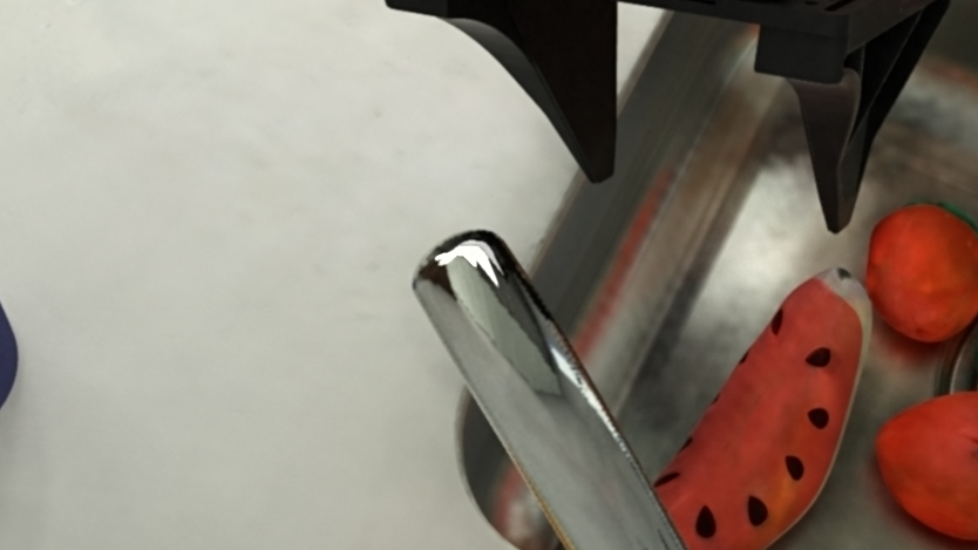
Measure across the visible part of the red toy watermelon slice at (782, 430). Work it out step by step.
Real size ~ 5.0 cm
Edges: (722, 387), (832, 465)
Size in the image = sqrt((832 - 722)**2 + (465 - 387)**2) = 135 px
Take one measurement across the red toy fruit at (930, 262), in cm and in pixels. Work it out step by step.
Real size ~ 5.5 cm
Edges: (921, 341), (937, 203)
Size in the image = sqrt((937 - 921)**2 + (341 - 203)**2) = 139 px
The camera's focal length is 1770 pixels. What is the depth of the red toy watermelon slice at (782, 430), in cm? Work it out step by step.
Depth = focal length * real size / size in the image = 1770 * 5.0 / 135 = 65.6 cm
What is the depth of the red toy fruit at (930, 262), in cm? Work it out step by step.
Depth = focal length * real size / size in the image = 1770 * 5.5 / 139 = 70.0 cm
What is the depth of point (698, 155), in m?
0.73
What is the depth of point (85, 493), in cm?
55.2
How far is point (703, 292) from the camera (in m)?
0.72
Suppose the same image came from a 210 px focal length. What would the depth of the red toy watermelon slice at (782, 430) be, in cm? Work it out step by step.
Depth = focal length * real size / size in the image = 210 * 5.0 / 135 = 7.8 cm
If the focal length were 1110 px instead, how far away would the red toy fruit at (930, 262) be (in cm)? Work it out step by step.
Depth = focal length * real size / size in the image = 1110 * 5.5 / 139 = 43.9 cm
